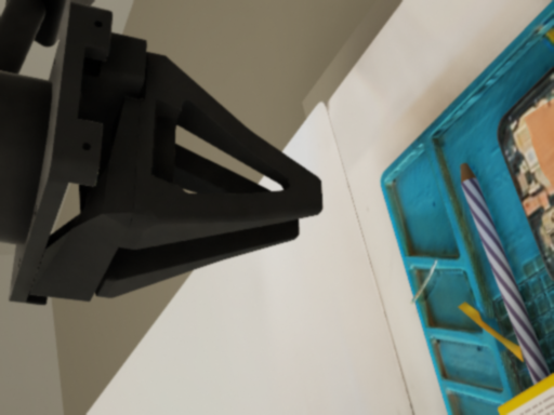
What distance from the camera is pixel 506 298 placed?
1.131 ft

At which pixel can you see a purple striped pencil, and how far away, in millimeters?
(484, 225), 358 millimeters

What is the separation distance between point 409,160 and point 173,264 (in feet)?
0.519

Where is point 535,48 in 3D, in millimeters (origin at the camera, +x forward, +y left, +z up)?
(335, -102, 63)

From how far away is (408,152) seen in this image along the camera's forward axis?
0.413m

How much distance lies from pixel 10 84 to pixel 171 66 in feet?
0.177

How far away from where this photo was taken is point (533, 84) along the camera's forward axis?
336 millimetres

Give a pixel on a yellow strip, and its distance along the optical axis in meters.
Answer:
[464, 307], 0.375 meters

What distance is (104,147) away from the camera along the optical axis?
1.009 feet

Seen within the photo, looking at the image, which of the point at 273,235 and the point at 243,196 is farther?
the point at 273,235

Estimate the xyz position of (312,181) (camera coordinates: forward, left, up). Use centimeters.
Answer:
(31.3, -1.3, 1.0)

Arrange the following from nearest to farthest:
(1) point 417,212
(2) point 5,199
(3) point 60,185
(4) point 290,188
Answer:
(3) point 60,185
(2) point 5,199
(4) point 290,188
(1) point 417,212

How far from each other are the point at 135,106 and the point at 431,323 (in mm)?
199

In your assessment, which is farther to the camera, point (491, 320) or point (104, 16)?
point (491, 320)

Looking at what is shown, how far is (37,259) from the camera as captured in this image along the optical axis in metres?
0.281

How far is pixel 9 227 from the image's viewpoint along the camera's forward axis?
270 millimetres

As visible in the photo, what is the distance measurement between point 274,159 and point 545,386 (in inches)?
5.23

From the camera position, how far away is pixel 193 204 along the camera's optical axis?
273 mm

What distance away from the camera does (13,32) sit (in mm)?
302
